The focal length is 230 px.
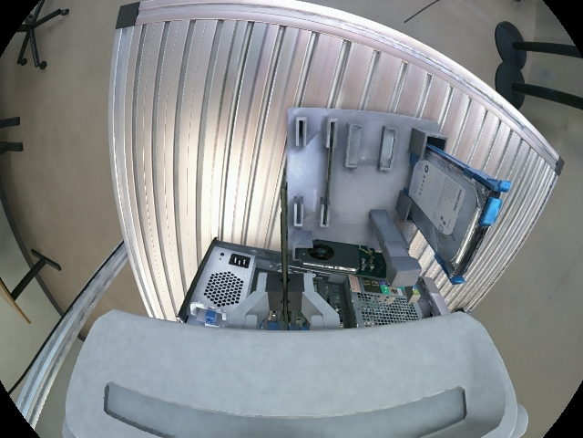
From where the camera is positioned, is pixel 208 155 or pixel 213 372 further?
pixel 208 155

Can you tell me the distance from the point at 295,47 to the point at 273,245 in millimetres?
294

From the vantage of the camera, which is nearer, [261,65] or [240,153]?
[261,65]

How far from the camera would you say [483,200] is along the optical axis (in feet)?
0.482

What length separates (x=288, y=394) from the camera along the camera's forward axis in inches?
2.52

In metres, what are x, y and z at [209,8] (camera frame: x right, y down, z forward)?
(-0.105, -0.270, 0.193)

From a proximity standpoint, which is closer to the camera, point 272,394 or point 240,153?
point 272,394

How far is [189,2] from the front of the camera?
181mm

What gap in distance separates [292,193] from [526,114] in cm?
142.2

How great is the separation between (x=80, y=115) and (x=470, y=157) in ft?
5.366

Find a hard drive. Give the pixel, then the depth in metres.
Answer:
(469, 203), 0.163 metres

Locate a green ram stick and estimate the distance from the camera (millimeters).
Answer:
(328,172), 279 millimeters

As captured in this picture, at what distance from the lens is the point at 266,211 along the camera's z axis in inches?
13.45

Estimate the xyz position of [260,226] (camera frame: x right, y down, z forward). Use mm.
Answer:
(-49, 12, 356)

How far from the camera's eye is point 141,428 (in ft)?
0.147

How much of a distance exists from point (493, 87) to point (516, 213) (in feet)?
2.983

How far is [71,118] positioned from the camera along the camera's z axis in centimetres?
80.3

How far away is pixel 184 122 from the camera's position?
0.272m

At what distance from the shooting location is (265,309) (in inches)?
4.84
